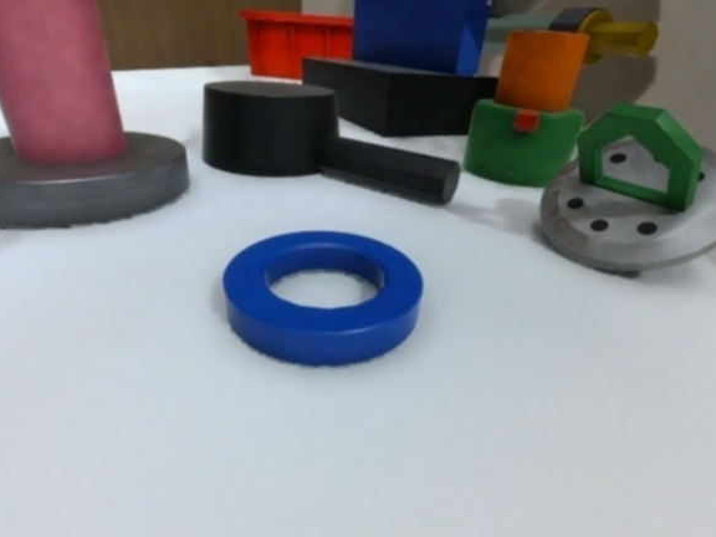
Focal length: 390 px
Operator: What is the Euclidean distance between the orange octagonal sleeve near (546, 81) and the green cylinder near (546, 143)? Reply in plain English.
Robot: I get 2.2 cm.
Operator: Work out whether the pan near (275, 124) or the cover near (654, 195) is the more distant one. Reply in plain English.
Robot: The pan.
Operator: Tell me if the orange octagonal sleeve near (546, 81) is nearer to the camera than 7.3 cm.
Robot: No.
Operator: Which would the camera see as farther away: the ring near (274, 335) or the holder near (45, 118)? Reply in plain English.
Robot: I think the holder.
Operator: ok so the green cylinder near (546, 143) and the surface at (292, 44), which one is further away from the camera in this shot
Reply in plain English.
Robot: Farther: the surface at (292, 44)
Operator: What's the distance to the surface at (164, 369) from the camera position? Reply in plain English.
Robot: Roughly 6.1 cm from the viewpoint.
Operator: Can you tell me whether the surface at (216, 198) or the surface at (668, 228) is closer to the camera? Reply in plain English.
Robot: The surface at (668, 228).
